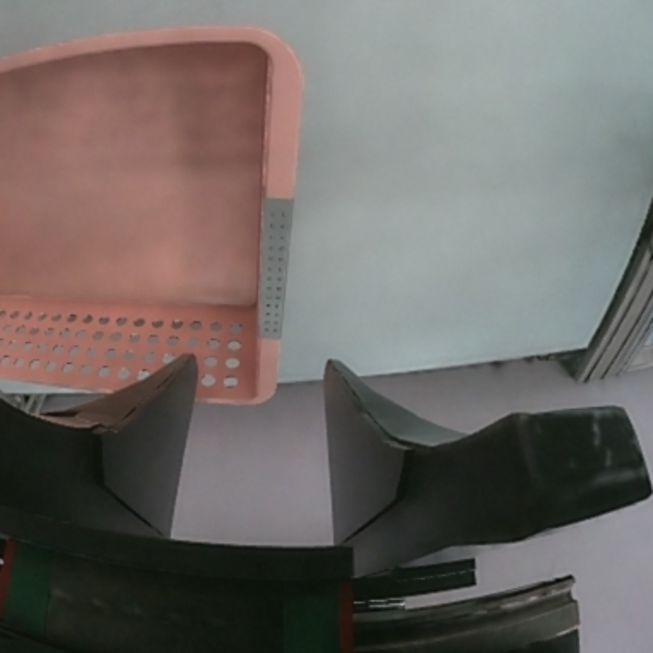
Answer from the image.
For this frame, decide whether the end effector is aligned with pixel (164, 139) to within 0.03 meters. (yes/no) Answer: No.
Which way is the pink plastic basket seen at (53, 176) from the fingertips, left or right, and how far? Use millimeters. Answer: left by 146
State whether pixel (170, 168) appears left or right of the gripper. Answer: left
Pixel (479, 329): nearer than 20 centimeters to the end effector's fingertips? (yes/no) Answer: No.
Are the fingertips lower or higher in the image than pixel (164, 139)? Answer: Lower.
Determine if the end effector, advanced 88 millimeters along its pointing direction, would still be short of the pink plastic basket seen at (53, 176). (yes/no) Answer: Yes.
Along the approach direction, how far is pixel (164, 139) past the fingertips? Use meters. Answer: 0.130
